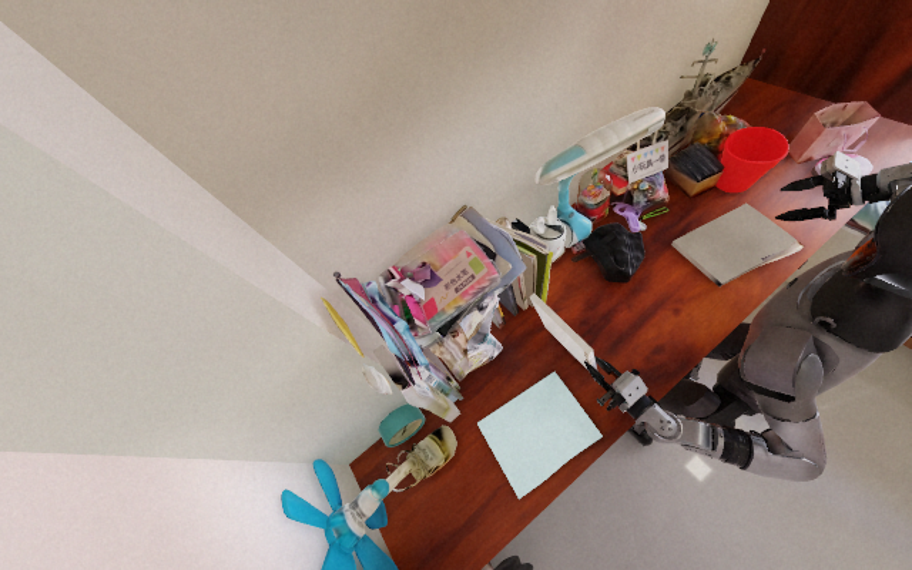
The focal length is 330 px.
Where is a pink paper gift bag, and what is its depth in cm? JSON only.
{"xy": [848, 127], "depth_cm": 86.3}
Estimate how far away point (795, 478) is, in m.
0.54
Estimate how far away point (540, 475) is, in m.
0.76
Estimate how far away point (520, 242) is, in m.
0.77
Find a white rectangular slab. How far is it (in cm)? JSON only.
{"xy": [567, 331], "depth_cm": 67.3}
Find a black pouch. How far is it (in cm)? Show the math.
Location: (613, 240)
Opposite edges: (588, 236), (639, 265)
Size in pixels = sqrt((639 - 588)**2 + (265 - 236)**2) = 59 px
True size ~ 16.2 cm
Distance = focal length * true size / size in pixels = 330 * 16.2 / 59 = 90.6 cm
